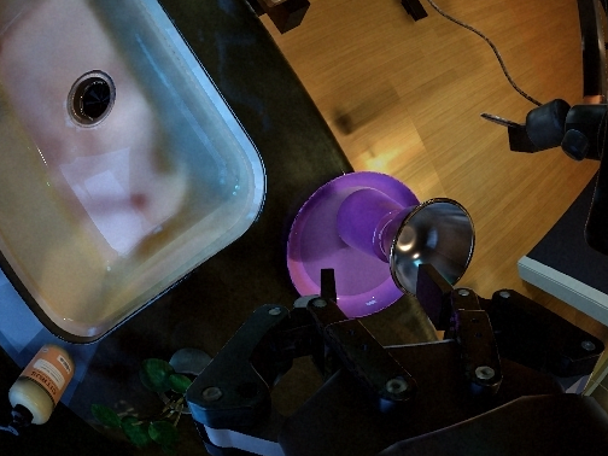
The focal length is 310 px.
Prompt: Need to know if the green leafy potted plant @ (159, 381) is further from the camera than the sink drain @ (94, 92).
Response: nope

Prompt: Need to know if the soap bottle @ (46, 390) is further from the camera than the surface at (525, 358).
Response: yep

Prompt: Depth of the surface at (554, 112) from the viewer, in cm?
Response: about 14.6cm

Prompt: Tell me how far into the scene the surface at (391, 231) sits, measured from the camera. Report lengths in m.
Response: about 0.261m

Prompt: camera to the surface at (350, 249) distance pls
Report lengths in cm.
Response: about 39.0cm

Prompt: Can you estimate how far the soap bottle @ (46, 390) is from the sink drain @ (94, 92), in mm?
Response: about 562mm

